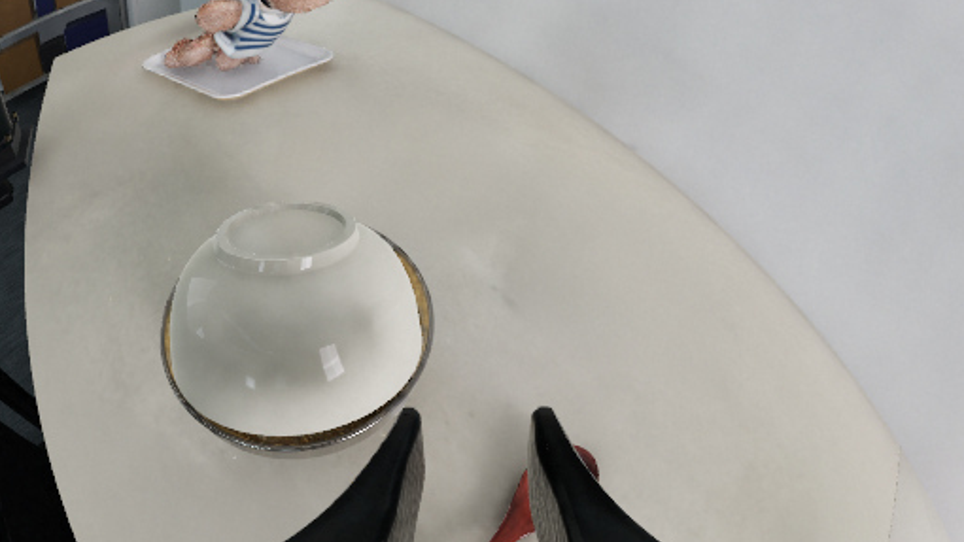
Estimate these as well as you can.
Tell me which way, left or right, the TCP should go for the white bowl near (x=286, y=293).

left

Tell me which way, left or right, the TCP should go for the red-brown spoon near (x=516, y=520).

right

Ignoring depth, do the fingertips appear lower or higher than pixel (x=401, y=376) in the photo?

lower

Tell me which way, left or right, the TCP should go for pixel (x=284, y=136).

left

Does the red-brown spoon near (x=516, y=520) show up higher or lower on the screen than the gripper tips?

lower

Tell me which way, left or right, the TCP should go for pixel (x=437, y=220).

left

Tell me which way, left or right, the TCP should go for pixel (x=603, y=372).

right

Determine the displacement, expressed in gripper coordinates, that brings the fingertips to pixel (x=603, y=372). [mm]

right: 92, then down: 93, then forward: 161

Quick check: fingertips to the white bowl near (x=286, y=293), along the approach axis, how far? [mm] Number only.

34

